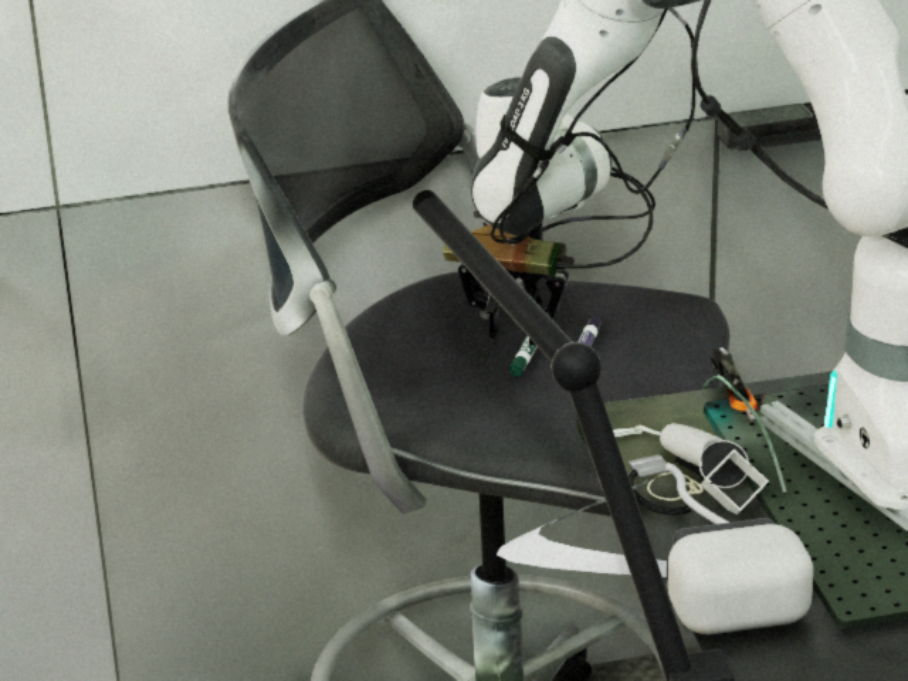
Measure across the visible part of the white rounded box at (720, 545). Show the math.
True size ≈ 12.3 cm
Endpoints: (668, 563), (781, 525)
Size in pixels = √((781 - 668)² + (563 - 525)²) = 119 px
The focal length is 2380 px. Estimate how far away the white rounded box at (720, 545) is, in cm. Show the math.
Depth = focal length × true size / size in pixels = 2380 × 12.3 / 119 = 246.0 cm
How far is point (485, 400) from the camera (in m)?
2.95
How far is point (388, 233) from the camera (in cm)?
326.0
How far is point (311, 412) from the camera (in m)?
2.95
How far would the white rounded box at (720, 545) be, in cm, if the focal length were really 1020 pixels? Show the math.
Depth = focal length × true size / size in pixels = 1020 × 12.3 / 119 = 105.4 cm
